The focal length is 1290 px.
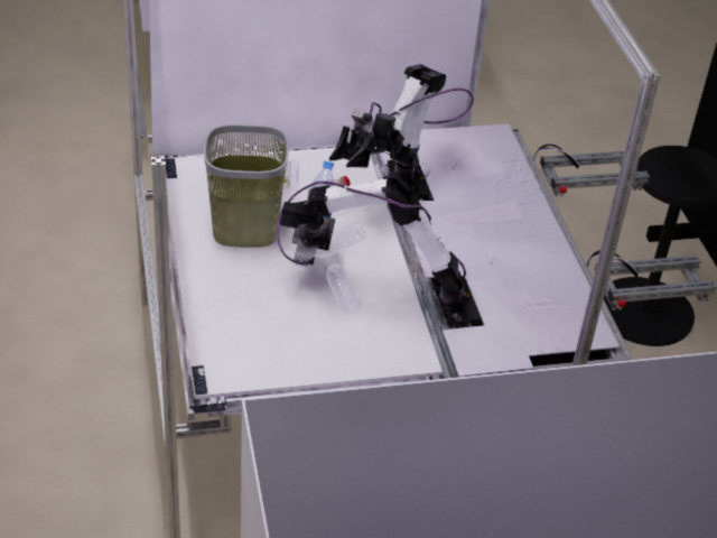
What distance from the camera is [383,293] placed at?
3.90m

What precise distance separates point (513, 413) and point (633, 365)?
0.24 metres

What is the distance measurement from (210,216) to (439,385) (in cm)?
195.1

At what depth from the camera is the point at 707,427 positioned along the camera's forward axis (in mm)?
2545

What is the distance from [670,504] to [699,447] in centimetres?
17.7

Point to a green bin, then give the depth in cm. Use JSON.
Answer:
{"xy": [235, 207], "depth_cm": 389.6}

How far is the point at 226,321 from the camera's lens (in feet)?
12.33

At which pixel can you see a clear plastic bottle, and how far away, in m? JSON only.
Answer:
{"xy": [346, 290], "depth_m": 3.797}

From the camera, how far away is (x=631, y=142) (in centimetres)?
316.0

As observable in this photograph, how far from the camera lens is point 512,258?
4.05 metres

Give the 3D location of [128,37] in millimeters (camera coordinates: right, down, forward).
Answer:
(-736, -740, 4124)

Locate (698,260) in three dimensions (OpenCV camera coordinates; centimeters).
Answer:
(107.0, -2.6, 405.9)

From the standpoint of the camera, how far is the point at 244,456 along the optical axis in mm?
2267

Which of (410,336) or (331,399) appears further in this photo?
(410,336)

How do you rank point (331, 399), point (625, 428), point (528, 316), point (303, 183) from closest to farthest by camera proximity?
point (331, 399)
point (625, 428)
point (528, 316)
point (303, 183)

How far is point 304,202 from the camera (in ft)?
12.29

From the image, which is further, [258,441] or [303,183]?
[303,183]

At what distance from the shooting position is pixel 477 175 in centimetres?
437.5

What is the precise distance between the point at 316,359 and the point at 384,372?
198mm
